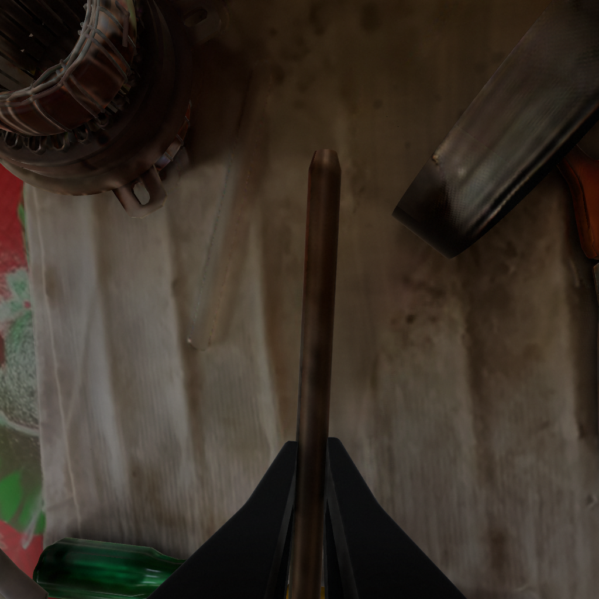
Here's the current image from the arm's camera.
Q: So which is further, the surface at 56,325 or the brown motor stator seen at 468,202?
A: the surface at 56,325
Q: I wonder if the surface at 6,310 is further away from the camera than the surface at 557,336. Answer yes or no.
A: yes
Q: Find out if the surface at 467,99 is farther than 30 centimetres from the camera
Answer yes or no.
A: no
Q: Does the camera see the surface at 151,568 from a shorter distance than the surface at 338,443? Answer yes or no.
A: no
Q: Let me know the depth of the surface at 256,526.
A: about 6.7 centimetres
